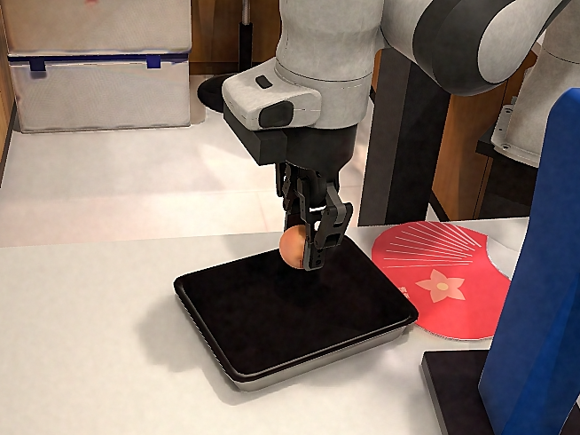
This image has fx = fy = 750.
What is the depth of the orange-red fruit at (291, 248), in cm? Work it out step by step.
True size: about 4.2 cm
Edge pixels: (291, 266), (293, 226)
Size in pixels = sqrt((293 - 291)^2 + (266 - 226)^2) = 40 px
Depth = focal length * true size / size in pixels = 750 * 4.2 / 40 = 78.8 cm
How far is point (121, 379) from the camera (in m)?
0.775
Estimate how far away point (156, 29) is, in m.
2.547
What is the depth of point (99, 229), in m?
2.269
